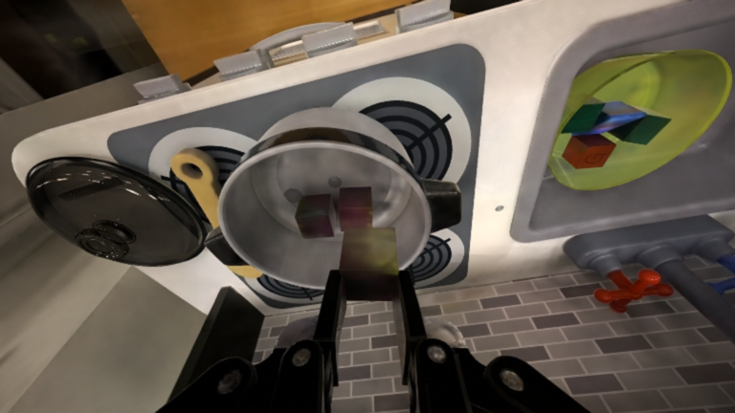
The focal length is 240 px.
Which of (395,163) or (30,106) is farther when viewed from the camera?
(30,106)

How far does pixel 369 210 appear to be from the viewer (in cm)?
17.8

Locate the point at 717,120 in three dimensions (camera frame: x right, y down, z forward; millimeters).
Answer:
(355, -87, 247)

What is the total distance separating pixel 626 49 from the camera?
0.203m

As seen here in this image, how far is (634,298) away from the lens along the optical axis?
208 millimetres

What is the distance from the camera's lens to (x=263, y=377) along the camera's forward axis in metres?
0.066

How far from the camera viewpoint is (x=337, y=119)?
13.1 centimetres

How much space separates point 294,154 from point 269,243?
0.227ft

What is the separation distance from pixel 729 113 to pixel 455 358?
39.8 centimetres

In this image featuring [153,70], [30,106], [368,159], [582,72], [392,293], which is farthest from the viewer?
[153,70]

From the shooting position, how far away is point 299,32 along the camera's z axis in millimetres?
223

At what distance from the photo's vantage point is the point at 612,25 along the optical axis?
0.130 m

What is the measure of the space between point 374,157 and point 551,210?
236 mm

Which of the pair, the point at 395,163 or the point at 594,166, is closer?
the point at 395,163

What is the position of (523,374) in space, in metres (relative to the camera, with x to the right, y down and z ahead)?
(0.039, 0.042, 0.061)

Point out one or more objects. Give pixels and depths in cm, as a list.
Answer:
- block (372,269): 10.2 cm
- orange cube (579,147): 23.9 cm
- dark transparent lid (122,228): 19.3 cm
- wooden spoon (180,162): 16.6 cm

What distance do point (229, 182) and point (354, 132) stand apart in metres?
0.066

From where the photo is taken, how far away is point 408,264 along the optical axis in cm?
16.9
